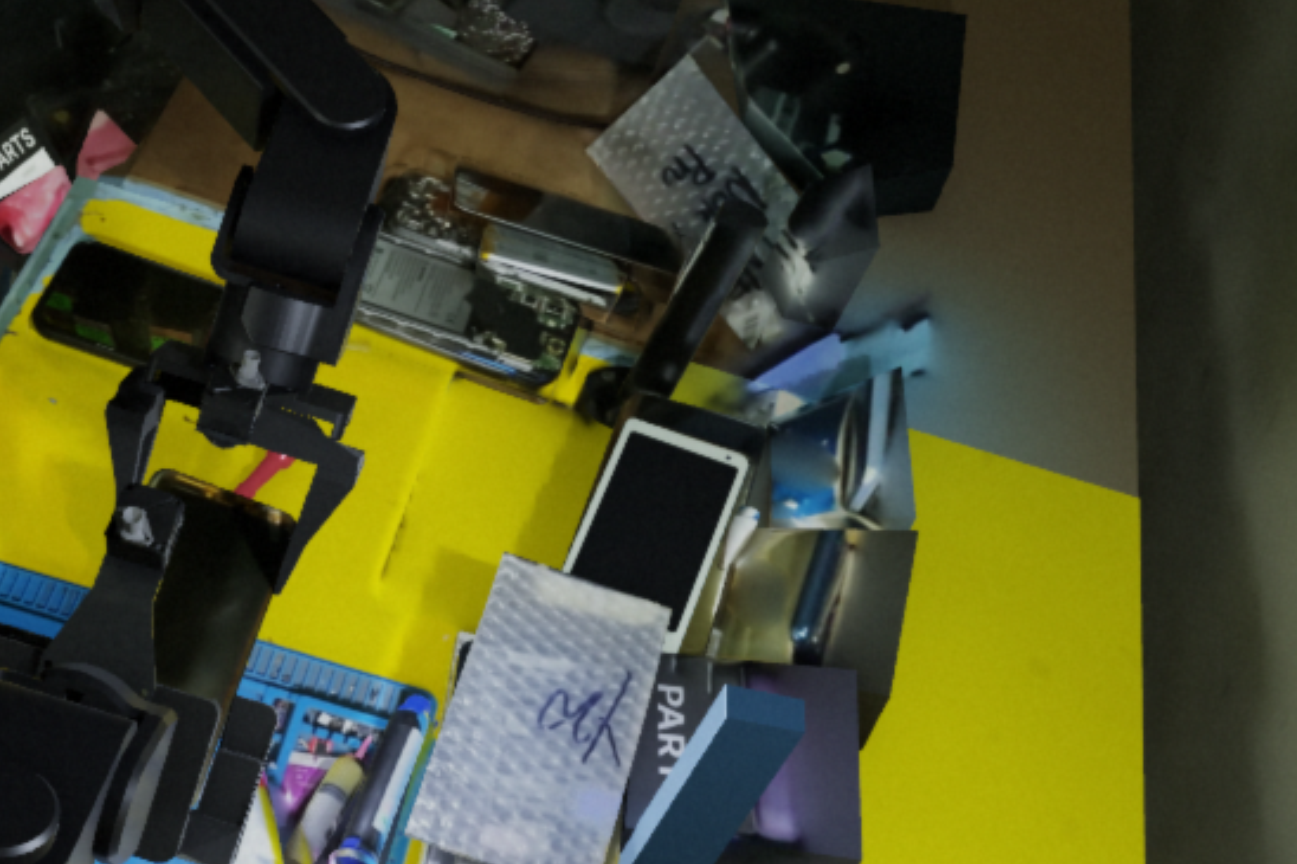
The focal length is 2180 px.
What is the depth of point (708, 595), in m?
1.172
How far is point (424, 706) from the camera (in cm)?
112.2
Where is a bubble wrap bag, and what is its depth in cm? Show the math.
Pixel: (512, 732)
Endpoints: (454, 694), (634, 754)
Apparent size = sqrt((634 - 454)^2 + (754 - 694)^2) = 190 px
Physical size ≈ 9.3 cm
Depth = focal length * physical size / apparent size = 2180 * 9.3 / 190 = 106.7 cm
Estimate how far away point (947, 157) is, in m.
1.523
